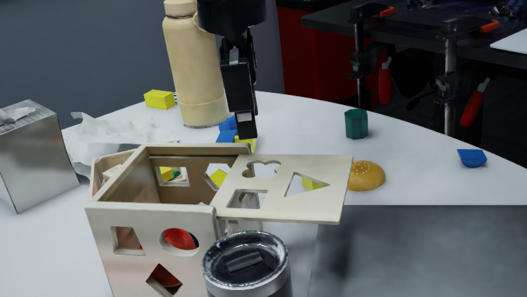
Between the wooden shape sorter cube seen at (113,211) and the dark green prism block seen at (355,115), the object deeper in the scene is the dark green prism block.
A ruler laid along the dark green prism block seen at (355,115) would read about 0.05 meters.
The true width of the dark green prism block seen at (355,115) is 0.04 meters.
